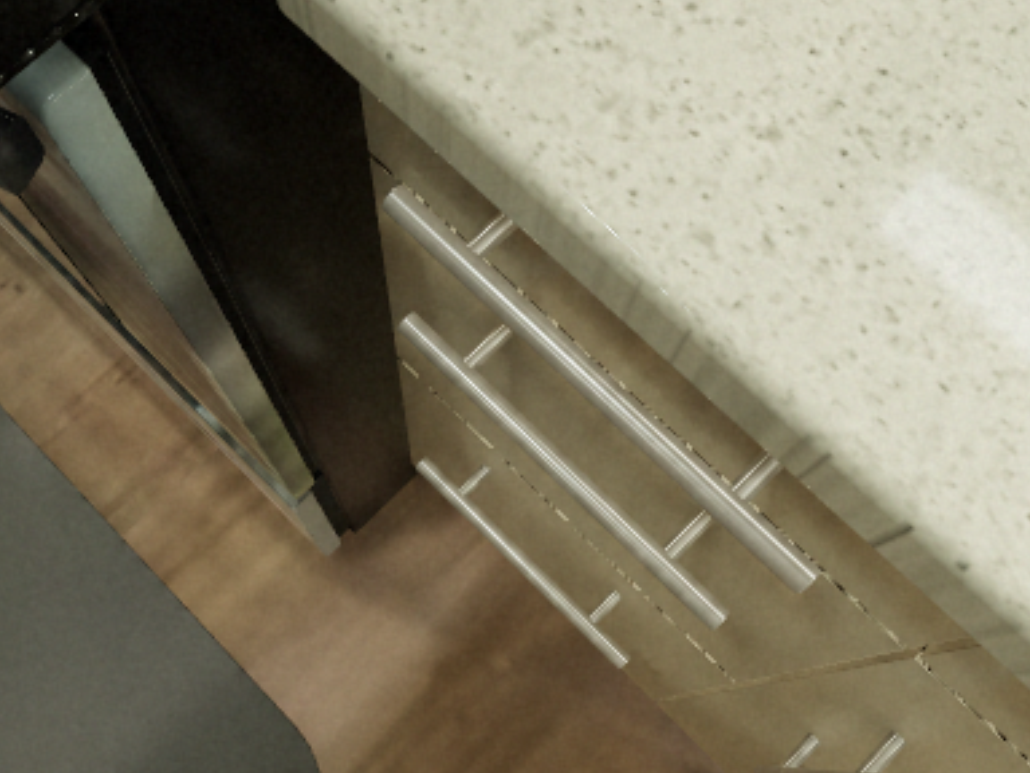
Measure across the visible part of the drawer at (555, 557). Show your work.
Physical size ≈ 30.7 cm
Edge pixels: (405, 412), (695, 692)
Size in the image = √((695 - 405)² + (692 - 412)²) = 403 px
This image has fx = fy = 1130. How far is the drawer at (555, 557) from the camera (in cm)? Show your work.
Depth = focal length · physical size / size in the image = 1130 · 30.7 / 403 = 86.1 cm
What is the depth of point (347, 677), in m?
1.136
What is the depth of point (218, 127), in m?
0.413
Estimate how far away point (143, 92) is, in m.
0.366
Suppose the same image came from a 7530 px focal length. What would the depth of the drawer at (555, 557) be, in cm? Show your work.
Depth = focal length · physical size / size in the image = 7530 · 30.7 / 403 = 573.6 cm
